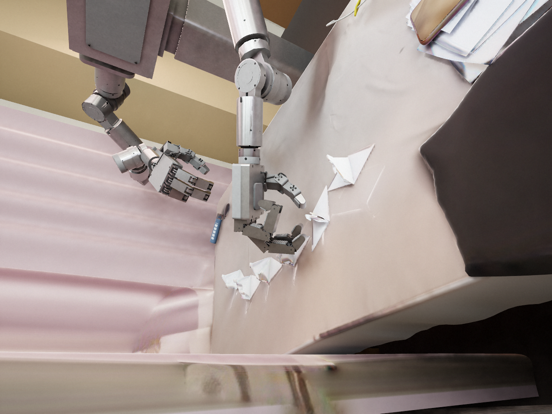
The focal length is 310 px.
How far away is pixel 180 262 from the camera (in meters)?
1.266

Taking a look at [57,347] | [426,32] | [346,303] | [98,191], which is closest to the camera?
[426,32]

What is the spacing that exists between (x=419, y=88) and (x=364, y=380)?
52.6cm

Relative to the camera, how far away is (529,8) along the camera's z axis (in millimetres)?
339

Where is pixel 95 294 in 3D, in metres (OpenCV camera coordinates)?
(-0.568, 0.275, 0.974)

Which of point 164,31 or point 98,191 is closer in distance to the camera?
point 164,31

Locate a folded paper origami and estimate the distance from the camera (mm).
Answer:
(318,230), 651 mm

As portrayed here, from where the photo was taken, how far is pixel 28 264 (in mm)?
1045

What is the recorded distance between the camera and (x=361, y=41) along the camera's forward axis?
0.659 meters

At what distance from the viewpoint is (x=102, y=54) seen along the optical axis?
89.0 centimetres

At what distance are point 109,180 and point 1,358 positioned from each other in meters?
1.089

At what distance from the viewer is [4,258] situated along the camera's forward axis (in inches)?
40.17

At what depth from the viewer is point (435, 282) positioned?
0.397 meters

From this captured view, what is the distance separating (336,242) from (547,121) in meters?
0.360

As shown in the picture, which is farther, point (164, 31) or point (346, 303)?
point (164, 31)

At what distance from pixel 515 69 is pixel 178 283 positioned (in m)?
1.207

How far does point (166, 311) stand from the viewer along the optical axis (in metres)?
1.051

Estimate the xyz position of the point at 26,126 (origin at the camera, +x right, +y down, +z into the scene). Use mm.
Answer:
(-1038, -335, 1292)

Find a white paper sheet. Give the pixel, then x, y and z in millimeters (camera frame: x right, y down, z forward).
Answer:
(459, 19), at (241, -246, 407)
